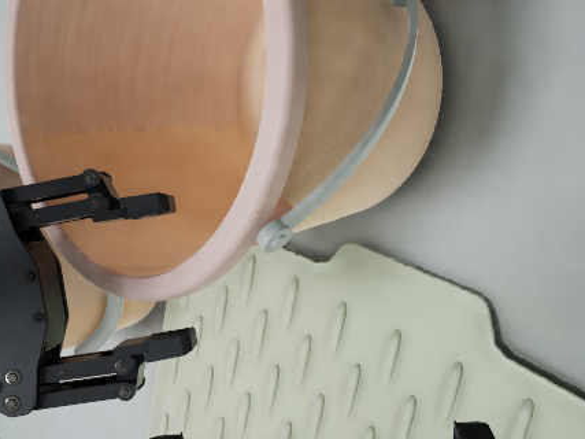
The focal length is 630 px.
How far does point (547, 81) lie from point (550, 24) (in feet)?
0.088

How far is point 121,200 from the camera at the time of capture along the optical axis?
25.2 centimetres

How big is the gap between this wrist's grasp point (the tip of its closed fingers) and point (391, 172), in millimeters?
173

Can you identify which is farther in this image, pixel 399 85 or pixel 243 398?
pixel 243 398

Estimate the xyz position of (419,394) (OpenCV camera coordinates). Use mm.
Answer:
(73, 100, 358)

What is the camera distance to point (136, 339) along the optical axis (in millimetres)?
263

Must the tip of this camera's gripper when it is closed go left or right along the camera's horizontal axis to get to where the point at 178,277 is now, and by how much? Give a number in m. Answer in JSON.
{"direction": "left", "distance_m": 0.051}

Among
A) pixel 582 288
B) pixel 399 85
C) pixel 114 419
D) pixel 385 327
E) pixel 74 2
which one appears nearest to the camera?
pixel 399 85

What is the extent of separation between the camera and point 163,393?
518mm

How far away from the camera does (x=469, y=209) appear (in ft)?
1.091

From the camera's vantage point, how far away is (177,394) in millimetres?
506

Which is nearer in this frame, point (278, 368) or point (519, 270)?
point (519, 270)

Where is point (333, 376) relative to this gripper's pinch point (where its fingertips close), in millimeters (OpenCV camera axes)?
(19, 39, 228)

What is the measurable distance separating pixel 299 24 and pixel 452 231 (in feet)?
0.582

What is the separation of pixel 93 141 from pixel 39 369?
139 mm

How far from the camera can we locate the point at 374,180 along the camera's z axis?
30.7 cm

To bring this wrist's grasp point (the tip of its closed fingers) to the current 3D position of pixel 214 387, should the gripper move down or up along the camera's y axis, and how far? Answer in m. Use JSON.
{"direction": "down", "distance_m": 0.066}

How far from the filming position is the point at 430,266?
351mm

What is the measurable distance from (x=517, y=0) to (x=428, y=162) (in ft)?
0.304

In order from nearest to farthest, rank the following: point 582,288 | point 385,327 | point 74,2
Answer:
point 582,288 < point 74,2 < point 385,327

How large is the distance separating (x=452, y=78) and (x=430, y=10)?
0.130ft

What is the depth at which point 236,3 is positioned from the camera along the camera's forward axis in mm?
384

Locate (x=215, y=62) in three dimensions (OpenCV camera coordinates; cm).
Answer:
(-4.9, -10.0, 40.1)

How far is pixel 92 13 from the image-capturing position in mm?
333

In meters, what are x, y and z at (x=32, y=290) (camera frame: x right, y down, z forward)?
(-0.102, 0.028, 0.247)

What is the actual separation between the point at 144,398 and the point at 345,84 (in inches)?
15.44

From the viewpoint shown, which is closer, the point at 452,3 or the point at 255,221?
the point at 255,221
